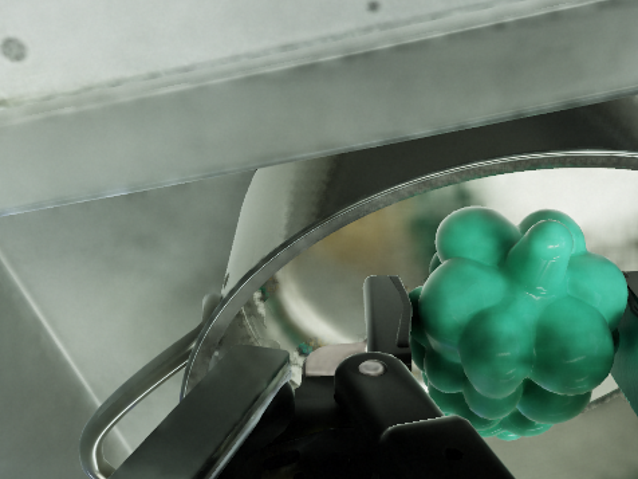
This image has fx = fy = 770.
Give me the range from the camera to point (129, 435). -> 24.8 centimetres or so.
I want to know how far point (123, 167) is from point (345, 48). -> I'd say 3.3 centimetres.
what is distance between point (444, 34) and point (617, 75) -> They're about 2.2 centimetres apart.
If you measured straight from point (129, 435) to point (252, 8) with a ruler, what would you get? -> My estimate is 18.8 centimetres.
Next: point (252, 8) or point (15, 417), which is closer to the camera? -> It looks like point (252, 8) is nearer.
